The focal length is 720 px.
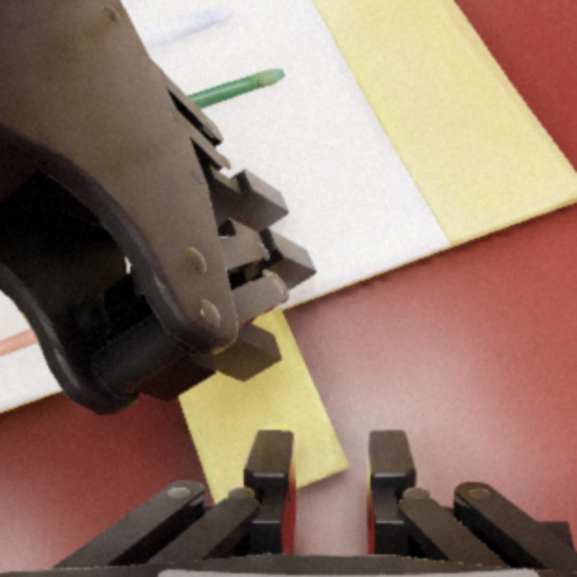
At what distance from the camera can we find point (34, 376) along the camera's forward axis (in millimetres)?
172

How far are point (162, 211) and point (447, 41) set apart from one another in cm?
13.8

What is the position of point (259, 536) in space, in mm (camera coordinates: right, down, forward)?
(-5, 39, 109)

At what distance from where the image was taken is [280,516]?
0.361 ft

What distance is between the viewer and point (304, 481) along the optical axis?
157 millimetres

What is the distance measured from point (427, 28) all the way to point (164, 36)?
3.24 inches

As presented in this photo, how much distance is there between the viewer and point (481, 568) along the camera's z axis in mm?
82

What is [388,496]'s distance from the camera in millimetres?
115

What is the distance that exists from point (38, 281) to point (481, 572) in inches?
3.05

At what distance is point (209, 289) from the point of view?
0.361 ft

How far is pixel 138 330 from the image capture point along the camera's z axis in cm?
10.8

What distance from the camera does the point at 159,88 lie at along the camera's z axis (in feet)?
0.45

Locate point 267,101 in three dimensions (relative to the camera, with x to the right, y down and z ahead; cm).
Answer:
(-0.7, -5.4, 20.5)

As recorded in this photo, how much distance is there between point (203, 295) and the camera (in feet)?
0.35

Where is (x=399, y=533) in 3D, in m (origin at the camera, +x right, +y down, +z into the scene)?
(0.017, 0.038, 0.107)

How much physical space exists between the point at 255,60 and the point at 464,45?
0.07 metres

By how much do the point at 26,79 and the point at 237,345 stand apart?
0.06 metres

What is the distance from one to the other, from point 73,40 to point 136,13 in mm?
121
